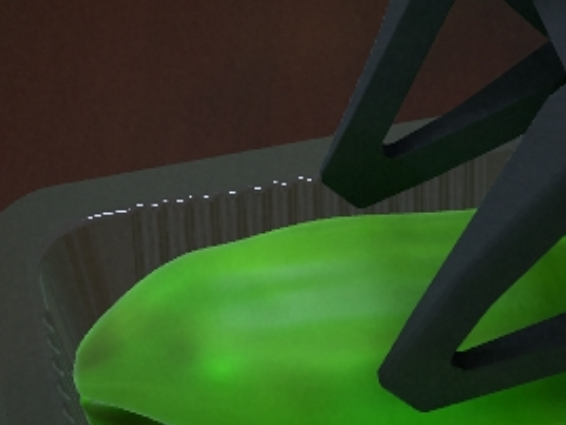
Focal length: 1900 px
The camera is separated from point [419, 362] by 378 millimeters.
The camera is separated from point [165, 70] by 594 millimeters.
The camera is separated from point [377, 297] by 389 millimeters.
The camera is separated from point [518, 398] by 399 millimeters.
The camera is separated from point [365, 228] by 401 millimeters.
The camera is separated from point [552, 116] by 342 millimeters.
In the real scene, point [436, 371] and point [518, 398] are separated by 28 millimeters, point to point.
